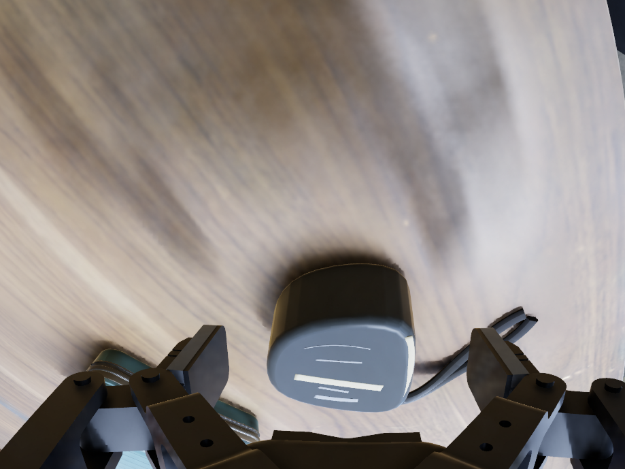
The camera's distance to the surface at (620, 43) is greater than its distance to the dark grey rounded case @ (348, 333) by thirty centimetres.
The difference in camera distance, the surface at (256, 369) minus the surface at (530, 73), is eleven centimetres.
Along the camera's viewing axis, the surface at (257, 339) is twenty centimetres out.
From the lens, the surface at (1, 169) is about fourteen centimetres away.
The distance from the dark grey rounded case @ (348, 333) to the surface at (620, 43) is fifty-nine centimetres.
